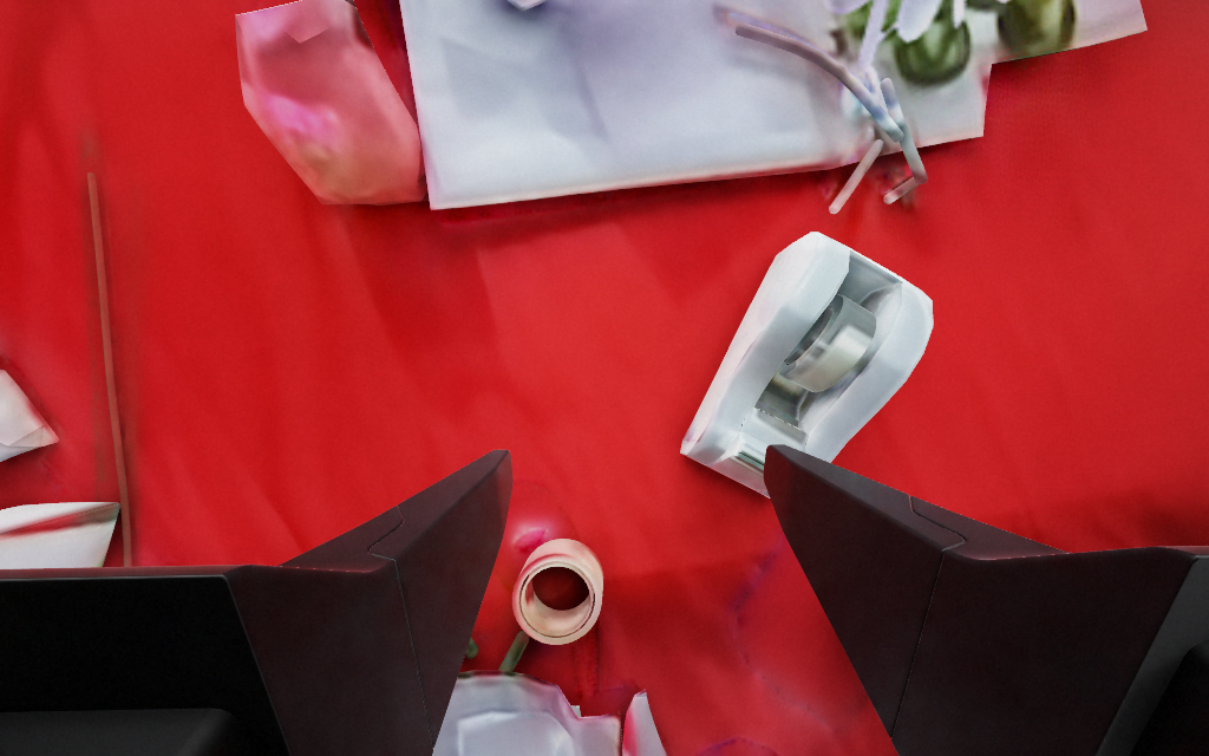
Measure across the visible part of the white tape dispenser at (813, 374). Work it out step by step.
Real size ≈ 9.7 cm
Opposite edges: (755, 489), (872, 260)
Apparent size = √((872 - 755)² + (489 - 260)²) = 257 px
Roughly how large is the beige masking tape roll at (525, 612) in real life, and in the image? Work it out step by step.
Real size ≈ 3.5 cm
Opposite edges: (513, 591), (601, 591)
Apparent size = 601 - 513 = 88 px
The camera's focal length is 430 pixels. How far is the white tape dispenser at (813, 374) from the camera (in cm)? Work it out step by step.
Distance = focal length × real size / apparent size = 430 × 9.7 / 257 = 16.2 cm
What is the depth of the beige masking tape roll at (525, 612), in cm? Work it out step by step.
Distance = focal length × real size / apparent size = 430 × 3.5 / 88 = 17.1 cm
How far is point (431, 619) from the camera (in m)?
0.068
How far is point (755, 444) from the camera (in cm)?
16.1
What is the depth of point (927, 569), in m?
0.061
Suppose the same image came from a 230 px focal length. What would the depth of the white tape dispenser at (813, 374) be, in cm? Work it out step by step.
Distance = focal length × real size / apparent size = 230 × 9.7 / 257 = 8.7 cm
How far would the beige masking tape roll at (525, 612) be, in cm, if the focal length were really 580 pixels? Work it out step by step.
Distance = focal length × real size / apparent size = 580 × 3.5 / 88 = 23.1 cm
